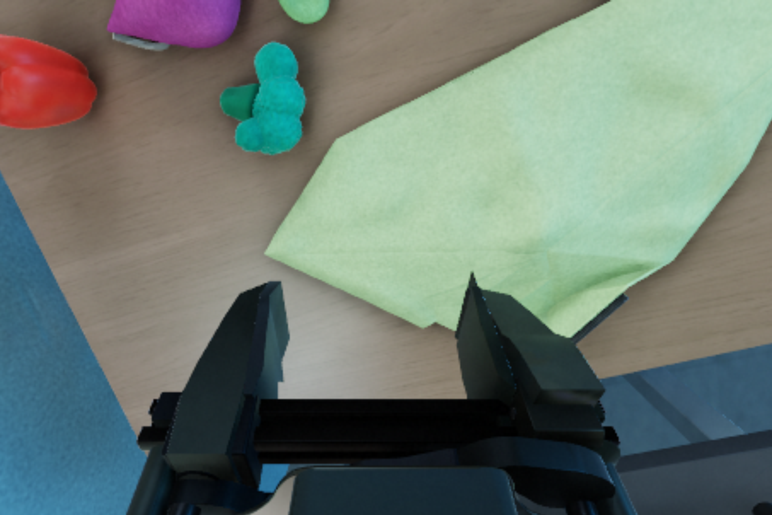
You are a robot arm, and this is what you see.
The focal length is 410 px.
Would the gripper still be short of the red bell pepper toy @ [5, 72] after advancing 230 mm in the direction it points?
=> No.
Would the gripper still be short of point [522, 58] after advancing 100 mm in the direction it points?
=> Yes.
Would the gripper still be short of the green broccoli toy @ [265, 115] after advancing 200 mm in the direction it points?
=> No.
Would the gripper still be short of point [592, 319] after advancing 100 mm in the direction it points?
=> No.
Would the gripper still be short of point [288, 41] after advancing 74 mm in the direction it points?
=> Yes.
